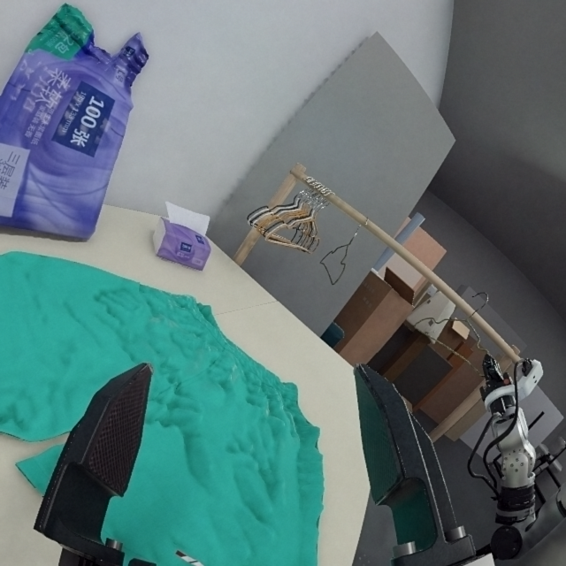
[request] vertical offset, wrist-cam image, gripper line to the large purple package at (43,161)
Report lengths in centimetres.
[reply] Up: 8.9 cm.
[request] How far past the fingertips, in the pointing direction, is point (96,185) in centimetres?
[reply] Approx. 32.3 cm.
[request] How do I reposition the tool tip sideways and up or down so it's aimed at point (96,185) in centimetres?
[reply] Left: 28.6 cm, then up: 2.6 cm.
